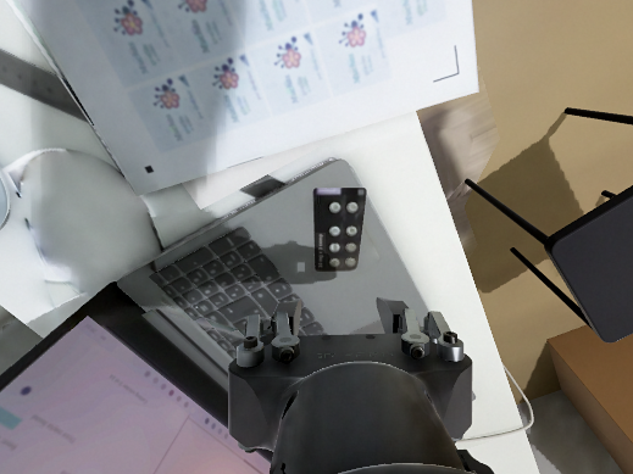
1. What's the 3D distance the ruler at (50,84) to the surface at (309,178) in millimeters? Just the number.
203
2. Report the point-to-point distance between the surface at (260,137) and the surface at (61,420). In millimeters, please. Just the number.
268
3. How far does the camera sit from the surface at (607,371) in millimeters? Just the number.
1181
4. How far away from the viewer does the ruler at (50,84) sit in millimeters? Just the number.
236
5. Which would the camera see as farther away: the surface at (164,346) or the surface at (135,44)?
surface at (164,346)
